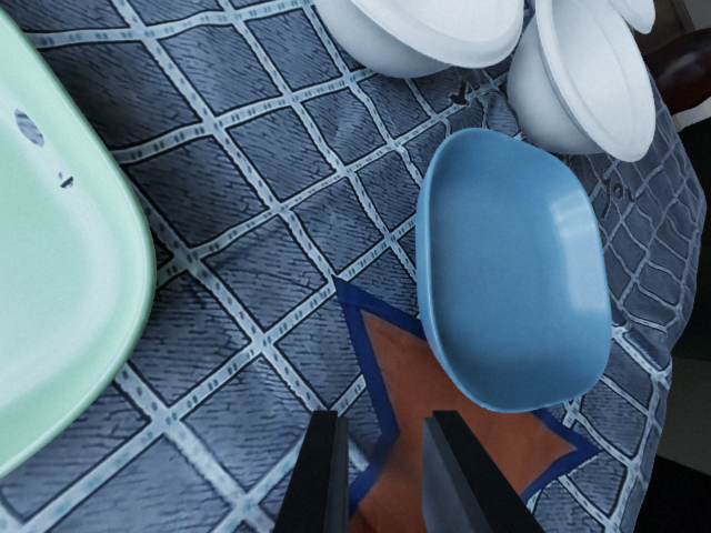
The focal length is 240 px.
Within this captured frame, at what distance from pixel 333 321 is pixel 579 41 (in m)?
0.292

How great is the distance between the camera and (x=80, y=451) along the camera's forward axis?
0.074 meters

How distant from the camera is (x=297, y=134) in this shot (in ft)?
0.381

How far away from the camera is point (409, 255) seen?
0.132 m

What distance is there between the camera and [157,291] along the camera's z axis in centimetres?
8.4

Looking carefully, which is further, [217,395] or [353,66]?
[353,66]

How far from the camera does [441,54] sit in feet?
0.317

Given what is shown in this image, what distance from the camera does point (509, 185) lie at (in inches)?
6.44

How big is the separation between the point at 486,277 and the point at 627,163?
10.61 inches

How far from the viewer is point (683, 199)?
28.4 centimetres

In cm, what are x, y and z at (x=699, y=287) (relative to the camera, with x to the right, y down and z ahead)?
(146.9, 8.8, 100.8)

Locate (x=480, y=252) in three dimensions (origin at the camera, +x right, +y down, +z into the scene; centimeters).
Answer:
(7.9, -0.9, 14.9)

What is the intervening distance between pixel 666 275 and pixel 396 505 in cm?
32.9

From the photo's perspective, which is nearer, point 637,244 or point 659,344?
point 659,344

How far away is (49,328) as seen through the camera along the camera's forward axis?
0.073 meters

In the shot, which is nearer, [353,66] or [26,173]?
[26,173]

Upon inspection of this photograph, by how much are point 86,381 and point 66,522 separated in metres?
0.051
